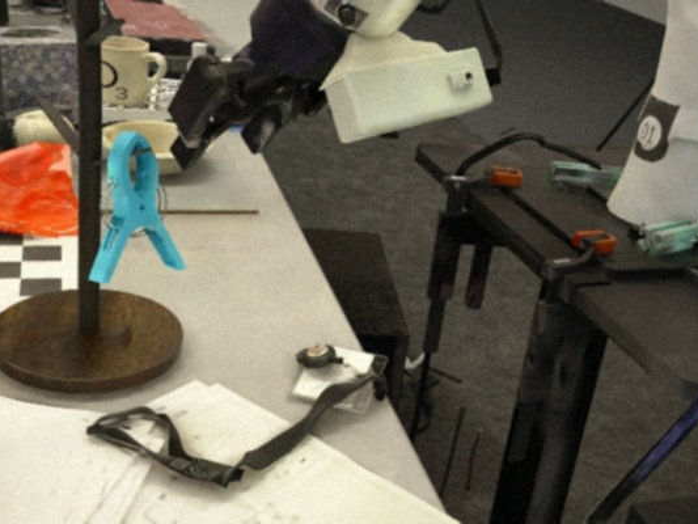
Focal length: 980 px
Input: Find the distance between the orange plastic bag seen at (32, 189) and the camera.
A: 1.63m
B: 1.16m
Output: B
Input: does the spot at (212, 20) sit closer to the lens than the blue clamp seen at (136, 207) does
A: Yes
B: No
Output: B
Input: Camera-to-black lanyard strap seen at (176, 453) range?
A: 0.75m
B: 0.52m
Output: A
Input: Work out how far the spot at (489, 358) is from the camera's viewpoint.
A: 0.59m
B: 5.13m
C: 2.50m
D: 1.22m
Output: C
